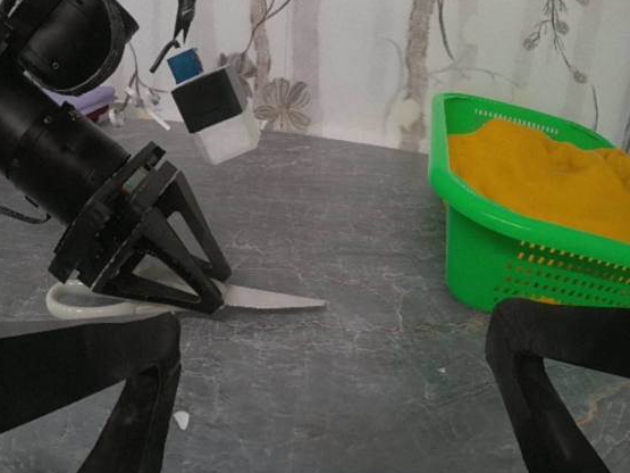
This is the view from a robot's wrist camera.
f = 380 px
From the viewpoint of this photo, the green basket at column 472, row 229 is 237 mm away.
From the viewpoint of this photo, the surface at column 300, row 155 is 517 mm away.
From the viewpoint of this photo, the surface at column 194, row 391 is 208 mm away.
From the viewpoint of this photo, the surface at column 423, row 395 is 217 mm away.
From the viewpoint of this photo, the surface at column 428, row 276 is 315 mm away.
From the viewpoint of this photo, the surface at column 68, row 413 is 179 mm away.
